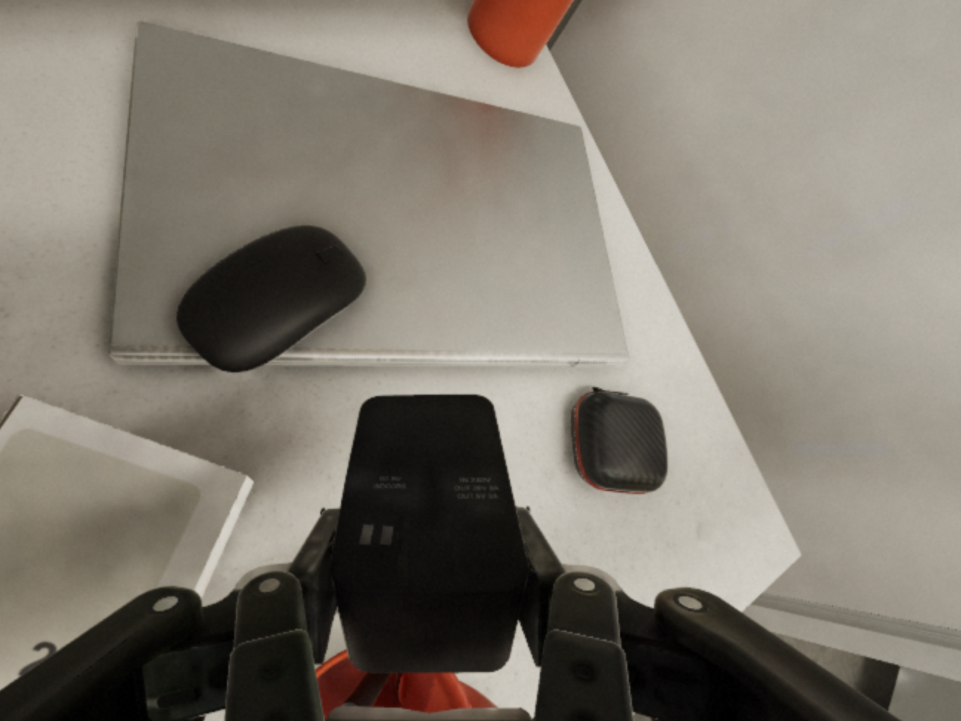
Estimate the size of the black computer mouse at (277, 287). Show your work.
Physical size ≈ 10.9 cm
Opposite edges: (194, 348), (342, 241)
Apparent size = √((342 - 194)² + (348 - 241)²) = 183 px
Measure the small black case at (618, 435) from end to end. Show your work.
Physical size ≈ 7.4 cm
Opposite edges: (618, 391), (618, 492)
Apparent size = 492 - 391 = 101 px
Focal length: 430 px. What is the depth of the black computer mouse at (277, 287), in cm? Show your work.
Distance = focal length · physical size / apparent size = 430 · 10.9 / 183 = 25.6 cm
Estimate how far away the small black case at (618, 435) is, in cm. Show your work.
Distance = focal length · physical size / apparent size = 430 · 7.4 / 101 = 31.5 cm
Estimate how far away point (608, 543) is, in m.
0.327
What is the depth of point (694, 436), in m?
0.383
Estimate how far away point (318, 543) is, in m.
0.112
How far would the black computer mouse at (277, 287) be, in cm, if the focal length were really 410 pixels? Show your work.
Distance = focal length · physical size / apparent size = 410 · 10.9 / 183 = 24.4 cm
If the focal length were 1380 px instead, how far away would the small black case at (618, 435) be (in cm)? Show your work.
Distance = focal length · physical size / apparent size = 1380 · 7.4 / 101 = 101.1 cm
